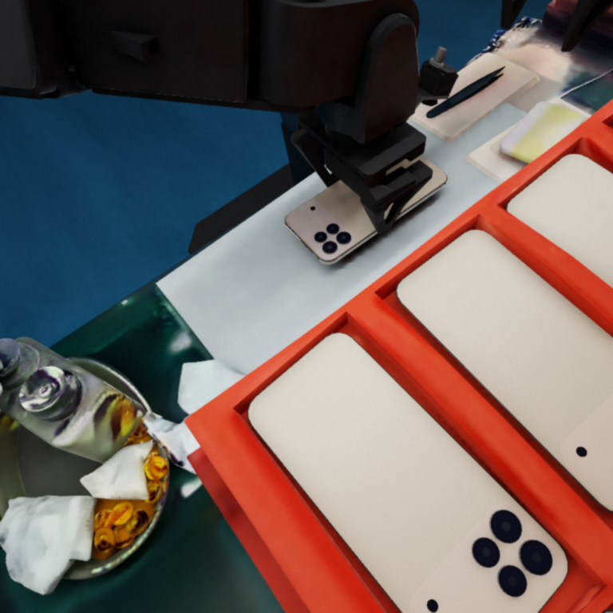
1. What's the distance from my viewpoint to the white tissues at column 29, row 532? (in cm) No need to be exact. Answer in JSON.
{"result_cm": 34}
2. Tell me the distance from the camera to the cream-white phone at column 433, row 492. (in cm) No need to be exact. Answer in JSON.
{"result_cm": 23}
3. Estimate the distance between the camera and the bottle at column 56, row 399. (in cm) No need to be exact. Answer in JSON.
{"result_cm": 32}
4. Depth estimate for the spot at pixel column 160, row 195, please. (in cm) No need to be exact. Answer in JSON.
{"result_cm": 160}
5. Out of the spot at pixel column 319, row 286 and the spot at pixel column 331, row 369, which one is the farther away? Answer in JSON.
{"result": "spot at pixel column 319, row 286"}
